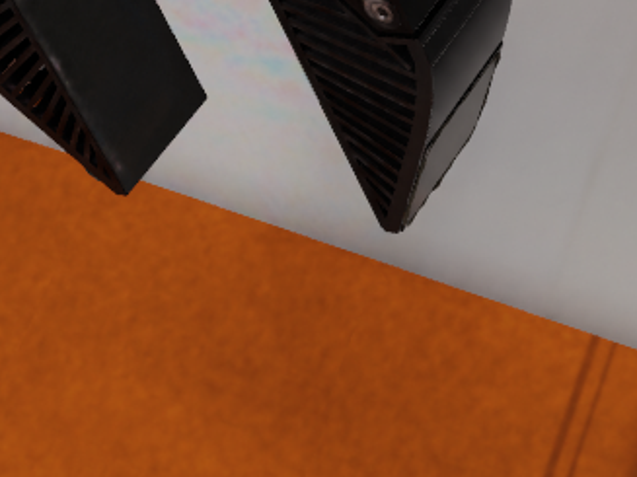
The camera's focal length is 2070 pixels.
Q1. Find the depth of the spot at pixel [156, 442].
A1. Seen from the camera, the spot at pixel [156, 442] lies at a depth of 42.4 cm.

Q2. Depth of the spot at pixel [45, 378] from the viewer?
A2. The distance between the lens and the spot at pixel [45, 378] is 43.0 cm.

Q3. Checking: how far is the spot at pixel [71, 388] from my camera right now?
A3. The z-distance from the camera to the spot at pixel [71, 388] is 42.9 cm.

